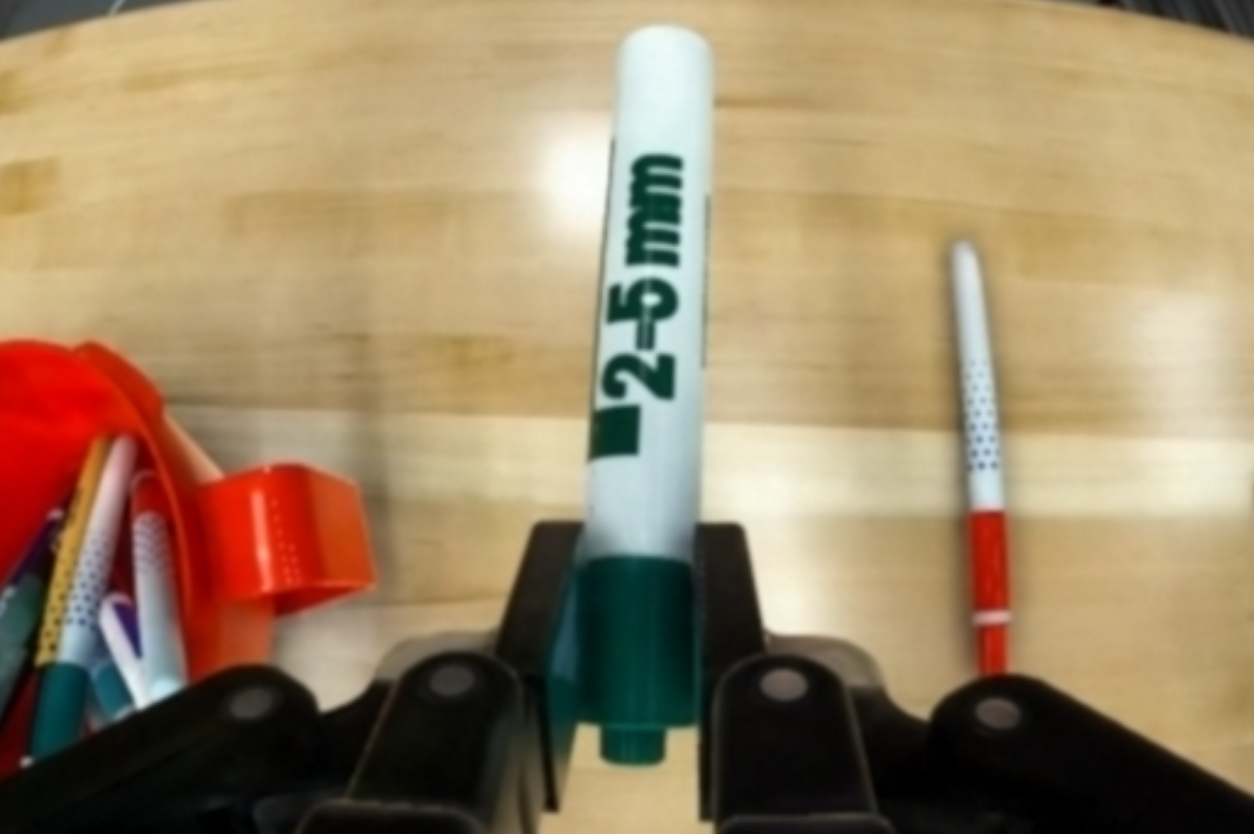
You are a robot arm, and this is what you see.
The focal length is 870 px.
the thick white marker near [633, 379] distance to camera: 0.12 m
